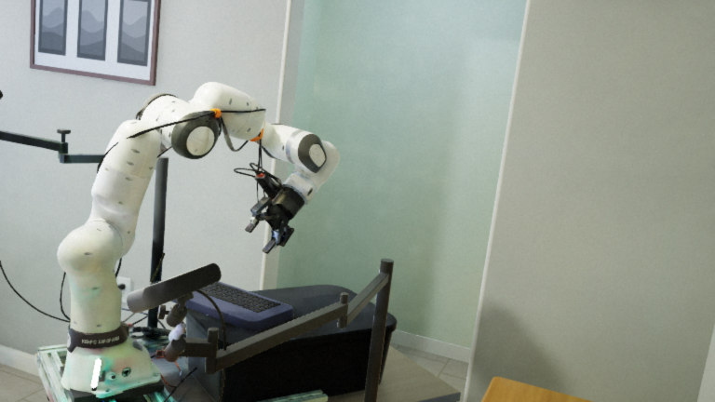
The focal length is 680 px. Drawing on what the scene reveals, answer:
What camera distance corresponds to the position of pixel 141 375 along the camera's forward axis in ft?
5.36

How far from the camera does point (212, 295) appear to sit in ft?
5.93

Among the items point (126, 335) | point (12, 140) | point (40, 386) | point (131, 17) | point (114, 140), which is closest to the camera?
point (114, 140)

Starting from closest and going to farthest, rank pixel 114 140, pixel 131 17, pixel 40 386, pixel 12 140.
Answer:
pixel 114 140 → pixel 12 140 → pixel 131 17 → pixel 40 386

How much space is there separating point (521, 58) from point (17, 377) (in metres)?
2.64

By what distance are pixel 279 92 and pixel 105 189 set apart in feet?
3.87

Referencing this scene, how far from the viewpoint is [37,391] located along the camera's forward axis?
10.058 ft

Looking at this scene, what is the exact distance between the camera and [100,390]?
156.0cm

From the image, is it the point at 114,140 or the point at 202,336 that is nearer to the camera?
the point at 114,140

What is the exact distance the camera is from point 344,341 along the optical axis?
1.73 metres

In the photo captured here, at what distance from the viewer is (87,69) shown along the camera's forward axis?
2.87 meters

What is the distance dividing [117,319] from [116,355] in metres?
0.08

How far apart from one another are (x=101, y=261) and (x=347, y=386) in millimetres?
707

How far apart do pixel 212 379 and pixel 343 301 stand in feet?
1.69

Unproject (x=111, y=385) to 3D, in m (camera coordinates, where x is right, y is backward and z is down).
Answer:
(-0.570, -1.583, 0.427)

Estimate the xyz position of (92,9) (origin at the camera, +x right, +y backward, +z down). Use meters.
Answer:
(-1.092, -2.823, -0.789)

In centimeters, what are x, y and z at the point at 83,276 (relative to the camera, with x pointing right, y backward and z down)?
(-58.6, -146.3, 16.2)

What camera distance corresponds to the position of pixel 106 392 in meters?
1.56

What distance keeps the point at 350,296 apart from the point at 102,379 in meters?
0.72

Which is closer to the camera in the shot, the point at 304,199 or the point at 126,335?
the point at 126,335

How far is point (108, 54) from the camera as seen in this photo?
9.261ft

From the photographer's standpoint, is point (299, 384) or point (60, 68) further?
point (60, 68)

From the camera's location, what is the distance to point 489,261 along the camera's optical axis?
236.2 cm
